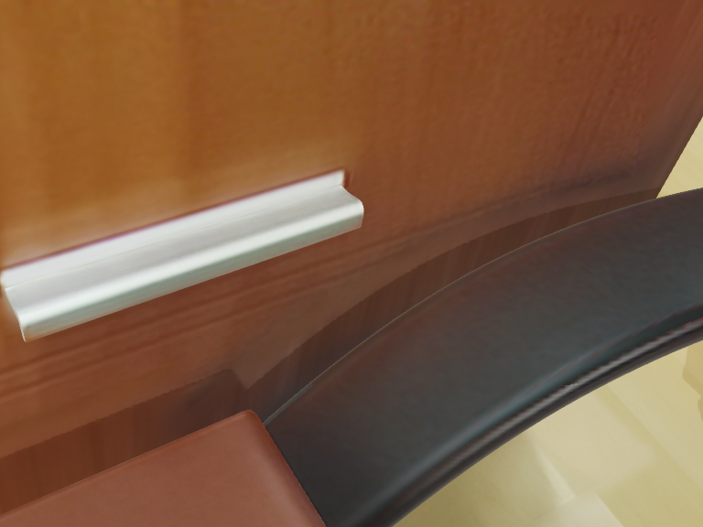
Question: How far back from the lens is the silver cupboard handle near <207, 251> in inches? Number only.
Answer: 10.0

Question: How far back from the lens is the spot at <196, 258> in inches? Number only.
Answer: 10.0

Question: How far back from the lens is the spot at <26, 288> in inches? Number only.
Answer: 9.5

